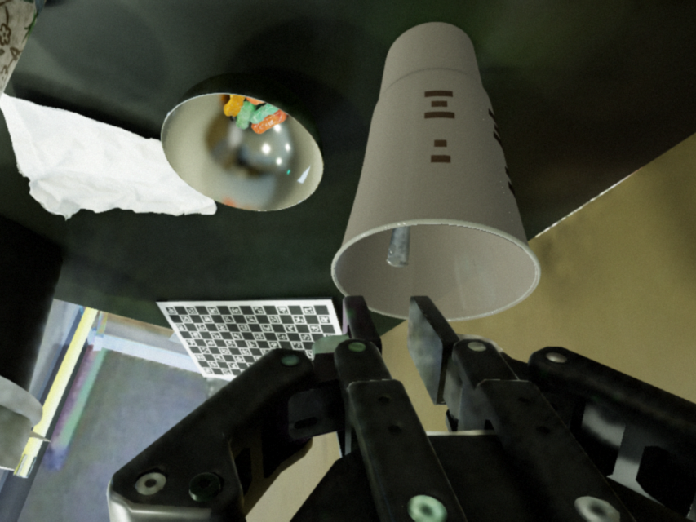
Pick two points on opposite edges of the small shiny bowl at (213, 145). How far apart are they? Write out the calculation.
Real span ≈ 12.3 cm
Opposite edges: (173, 105), (321, 178)
Span in pixels = √((321 - 173)² + (178 - 105)²) = 165 px
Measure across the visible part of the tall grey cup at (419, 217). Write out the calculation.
Real span ≈ 14.4 cm
Opposite edges: (381, 88), (451, 321)
Span in pixels = √((451 - 381)² + (321 - 88)²) = 243 px
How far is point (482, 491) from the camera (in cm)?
8.1
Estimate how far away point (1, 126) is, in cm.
44.6
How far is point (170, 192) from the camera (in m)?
0.47
